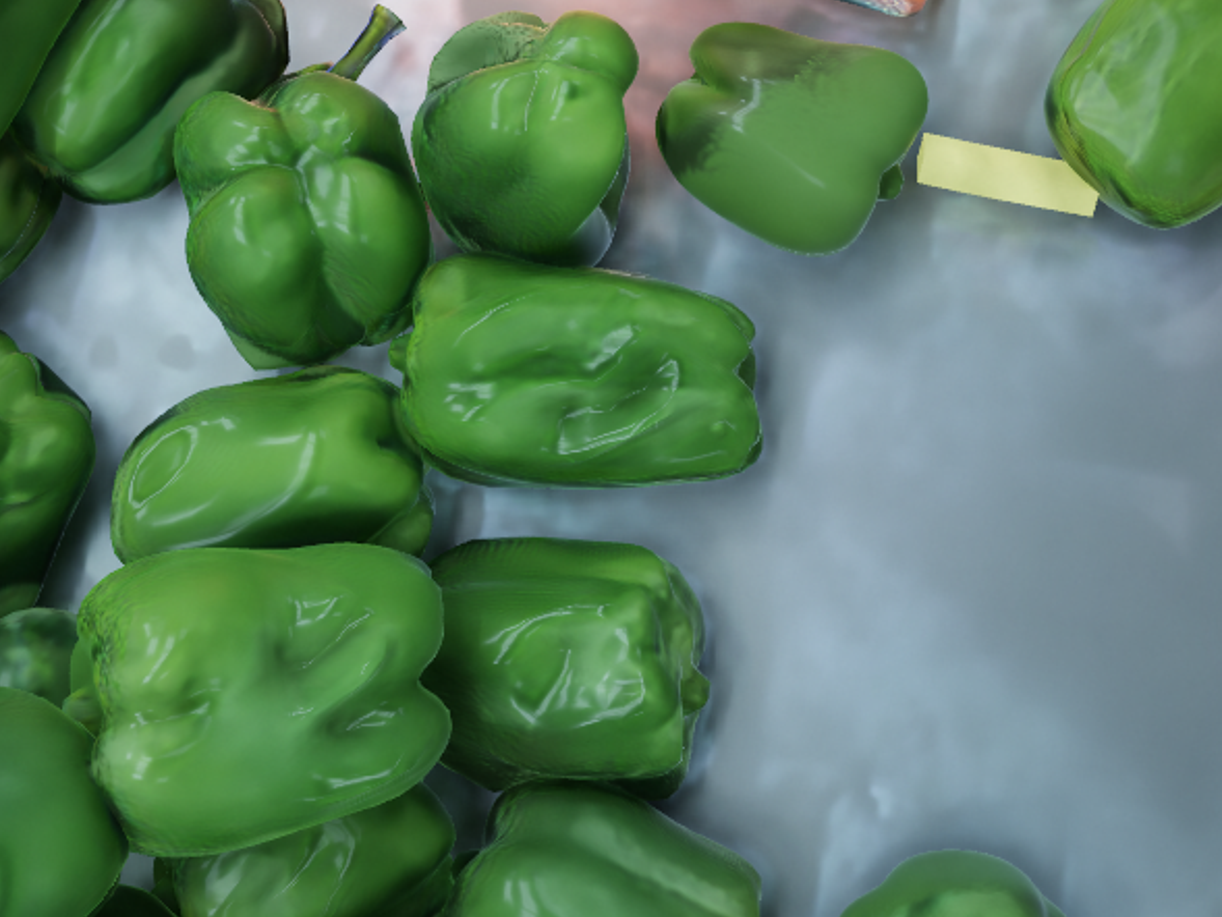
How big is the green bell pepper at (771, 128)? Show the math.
Actual size: about 8.2 cm
Endpoints: (668, 94), (902, 172)
Size in pixels = sqrt((902 - 668)^2 + (172 - 94)^2) = 247 px
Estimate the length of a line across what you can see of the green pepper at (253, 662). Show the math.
Actual size: about 8.0 cm
Endpoints: (245, 549), (266, 840)
Size in pixels = sqrt((266 - 245)^2 + (840 - 549)^2) = 292 px
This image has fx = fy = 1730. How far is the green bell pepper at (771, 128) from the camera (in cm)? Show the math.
Distance = focal length * actual size / size in pixels = 1730 * 8.2 / 247 = 57.4 cm
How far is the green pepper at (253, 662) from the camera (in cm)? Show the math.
Distance = focal length * actual size / size in pixels = 1730 * 8.0 / 292 = 47.4 cm
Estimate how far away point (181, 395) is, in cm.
60.7
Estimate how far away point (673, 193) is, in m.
0.62
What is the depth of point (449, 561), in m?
0.59
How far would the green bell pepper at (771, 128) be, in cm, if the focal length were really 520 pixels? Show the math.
Distance = focal length * actual size / size in pixels = 520 * 8.2 / 247 = 17.3 cm
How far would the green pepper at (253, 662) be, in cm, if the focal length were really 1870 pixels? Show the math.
Distance = focal length * actual size / size in pixels = 1870 * 8.0 / 292 = 51.2 cm
